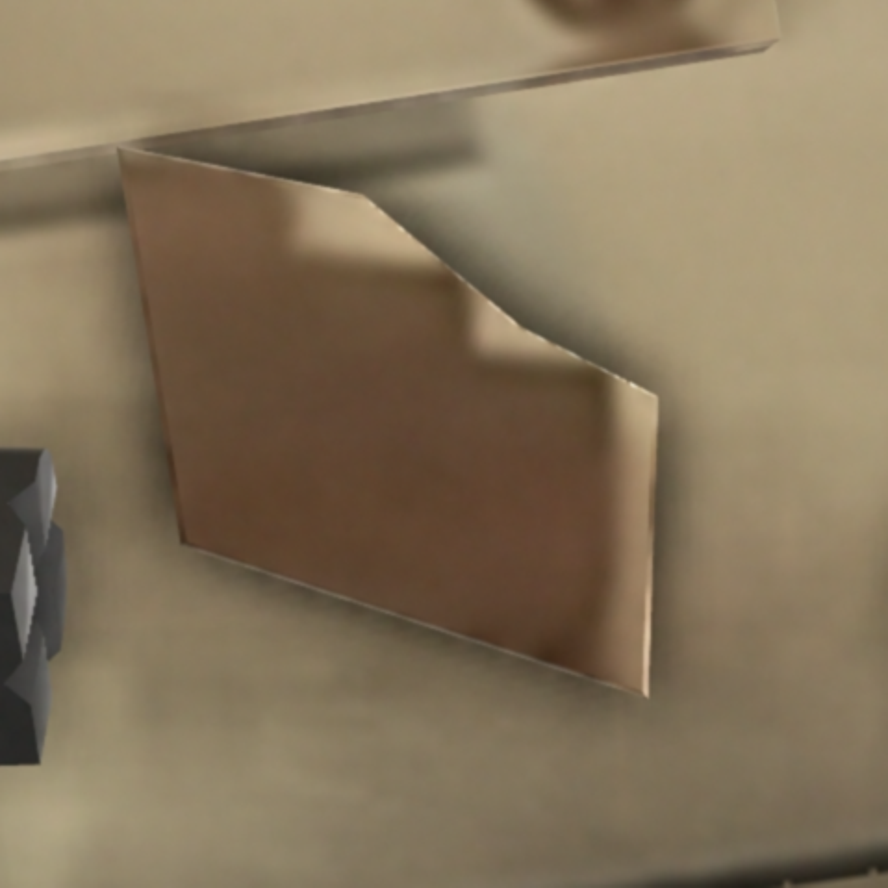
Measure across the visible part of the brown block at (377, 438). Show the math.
True size ≈ 2.8 cm
Edge pixels: (326, 593), (437, 256)
Size in pixels = √((437 − 326)² + (593 − 256)²) = 355 px
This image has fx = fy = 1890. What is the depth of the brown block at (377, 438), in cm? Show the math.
Distance = focal length × true size / size in pixels = 1890 × 2.8 / 355 = 14.9 cm
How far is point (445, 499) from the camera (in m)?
0.147
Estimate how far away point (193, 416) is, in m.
0.147
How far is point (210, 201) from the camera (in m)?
0.147
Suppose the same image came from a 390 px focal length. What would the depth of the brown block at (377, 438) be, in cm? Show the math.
Distance = focal length × true size / size in pixels = 390 × 2.8 / 355 = 3.1 cm
